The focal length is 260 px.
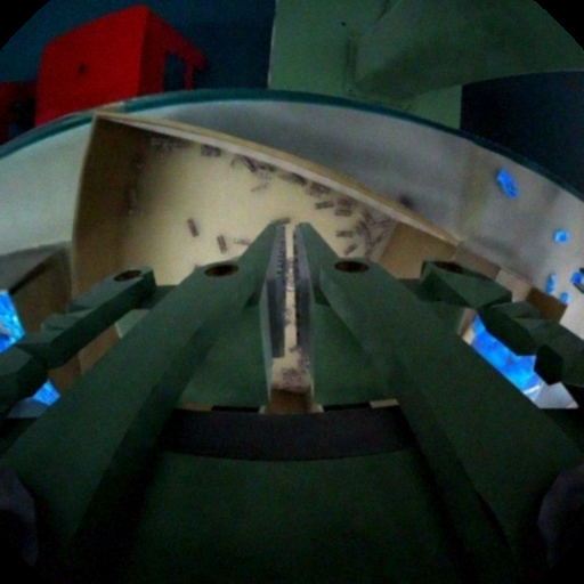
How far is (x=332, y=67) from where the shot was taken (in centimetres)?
45.4

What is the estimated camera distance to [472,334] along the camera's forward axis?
19.8 centimetres

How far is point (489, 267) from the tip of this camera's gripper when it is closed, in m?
0.19

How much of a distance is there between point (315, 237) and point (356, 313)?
59 millimetres

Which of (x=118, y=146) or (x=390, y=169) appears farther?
(x=390, y=169)

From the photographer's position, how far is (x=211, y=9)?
20.05 inches

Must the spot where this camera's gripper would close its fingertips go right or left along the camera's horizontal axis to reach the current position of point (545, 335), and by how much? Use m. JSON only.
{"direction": "right", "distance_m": 0.034}

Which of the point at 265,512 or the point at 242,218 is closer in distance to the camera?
the point at 265,512

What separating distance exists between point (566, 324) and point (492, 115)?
104.1 cm

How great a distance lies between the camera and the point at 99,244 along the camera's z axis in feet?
0.51

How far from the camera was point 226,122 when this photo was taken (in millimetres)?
170

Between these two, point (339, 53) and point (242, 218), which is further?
point (339, 53)

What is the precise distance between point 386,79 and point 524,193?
35.7 centimetres

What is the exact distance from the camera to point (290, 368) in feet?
0.96

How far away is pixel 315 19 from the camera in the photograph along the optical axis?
38.2cm

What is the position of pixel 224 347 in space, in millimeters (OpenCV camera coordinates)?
(-12, 10, 44)

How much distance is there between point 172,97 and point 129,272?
19.5cm

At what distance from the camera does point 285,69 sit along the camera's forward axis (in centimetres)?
44.7

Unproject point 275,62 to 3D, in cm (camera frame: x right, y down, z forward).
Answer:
(-3.8, -52.8, 43.6)

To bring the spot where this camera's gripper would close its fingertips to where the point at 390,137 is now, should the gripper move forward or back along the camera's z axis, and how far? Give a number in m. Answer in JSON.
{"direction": "forward", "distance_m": 0.071}

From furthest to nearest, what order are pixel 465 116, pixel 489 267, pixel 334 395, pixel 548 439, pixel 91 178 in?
pixel 465 116 > pixel 489 267 > pixel 91 178 > pixel 334 395 > pixel 548 439

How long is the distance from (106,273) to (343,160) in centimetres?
22.1

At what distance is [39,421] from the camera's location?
0.01m

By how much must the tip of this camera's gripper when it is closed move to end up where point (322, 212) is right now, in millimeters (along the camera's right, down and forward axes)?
(27, -47, 94)

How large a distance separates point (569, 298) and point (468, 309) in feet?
1.57

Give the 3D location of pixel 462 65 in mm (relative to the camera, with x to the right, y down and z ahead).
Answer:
(260, -345, 228)

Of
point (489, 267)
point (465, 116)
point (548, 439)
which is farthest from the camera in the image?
point (465, 116)
